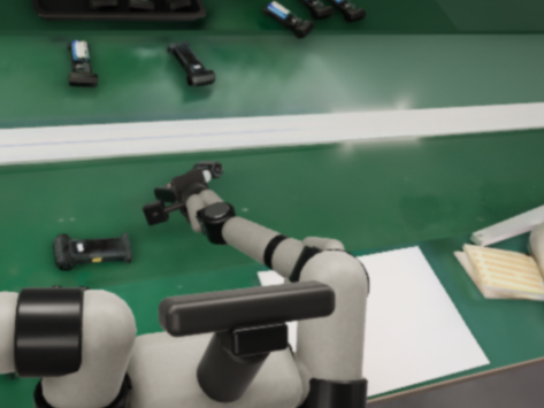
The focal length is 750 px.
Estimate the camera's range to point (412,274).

Around 1.76 metres

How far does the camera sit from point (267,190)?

Around 1.82 metres

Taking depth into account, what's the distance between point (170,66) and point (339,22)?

Around 0.63 metres

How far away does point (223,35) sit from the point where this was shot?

Around 2.16 metres

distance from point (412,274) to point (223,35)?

Around 0.90 metres

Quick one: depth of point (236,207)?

Around 1.75 metres

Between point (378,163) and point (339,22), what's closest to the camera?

Point (378,163)

